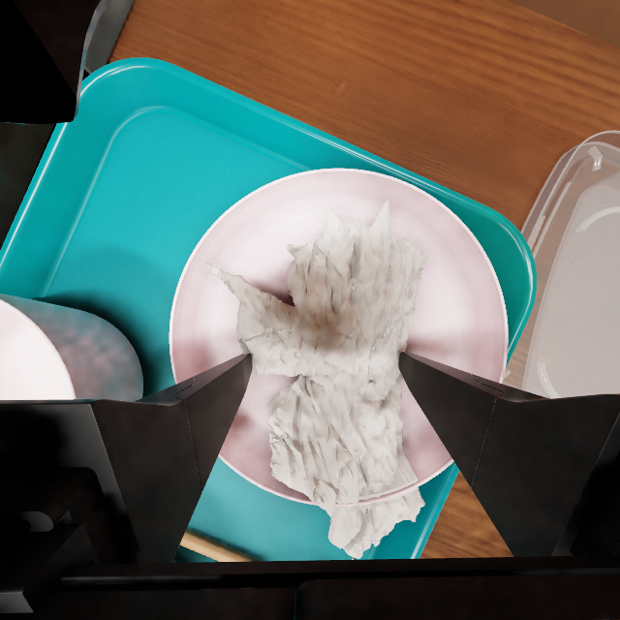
how far is it the crumpled white paper tissue at (340, 386) to the spot at (250, 347)
5.7cm

What is the distance between the camera and the spot at (45, 185)?
11.3cm

Can you tell how far the crumpled white paper tissue at (340, 386) is from the camera?
11.1cm

How far away from the viewer does the spot at (292, 258) sit?
12.3cm

How far off is the spot at (193, 209) from whoever took this picture?
12.6cm

The spot at (250, 347) is how far from the camera?
9.8cm

What is the distance between the camera and the spot at (217, 108)?
11.7cm

